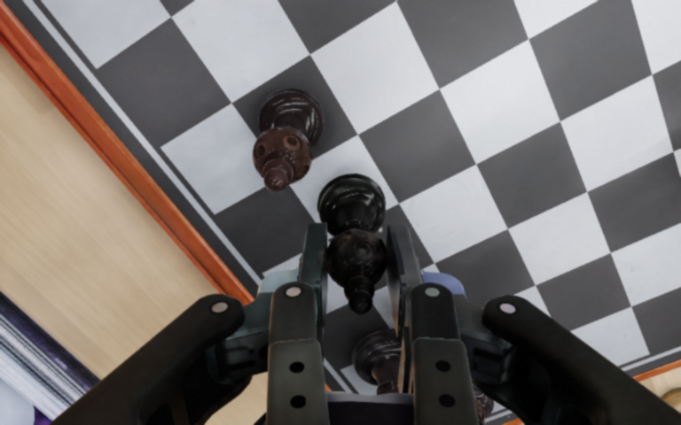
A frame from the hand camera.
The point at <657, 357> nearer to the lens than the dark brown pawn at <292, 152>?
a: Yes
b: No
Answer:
b
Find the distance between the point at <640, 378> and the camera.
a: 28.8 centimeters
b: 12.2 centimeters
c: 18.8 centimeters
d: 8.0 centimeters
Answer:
a
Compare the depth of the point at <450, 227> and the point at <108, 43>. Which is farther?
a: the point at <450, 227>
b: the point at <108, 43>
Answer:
a
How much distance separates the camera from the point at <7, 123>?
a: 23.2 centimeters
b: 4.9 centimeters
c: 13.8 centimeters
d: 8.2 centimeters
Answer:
a
